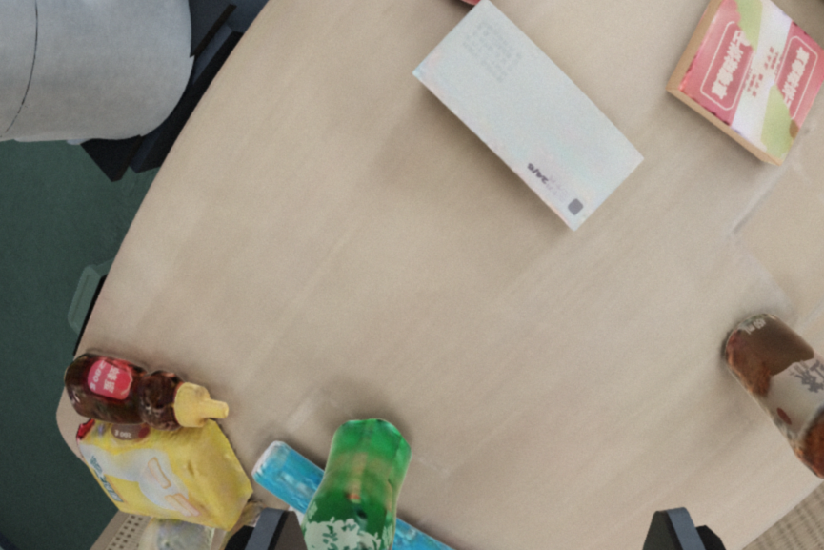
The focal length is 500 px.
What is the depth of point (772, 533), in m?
0.955
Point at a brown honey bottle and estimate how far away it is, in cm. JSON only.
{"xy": [127, 397], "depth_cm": 33.4}
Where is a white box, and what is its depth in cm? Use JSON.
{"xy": [512, 77], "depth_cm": 26.2}
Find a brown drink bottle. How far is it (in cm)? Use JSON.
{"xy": [772, 372], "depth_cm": 29.4}
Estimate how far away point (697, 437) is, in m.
0.391
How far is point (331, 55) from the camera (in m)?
0.315
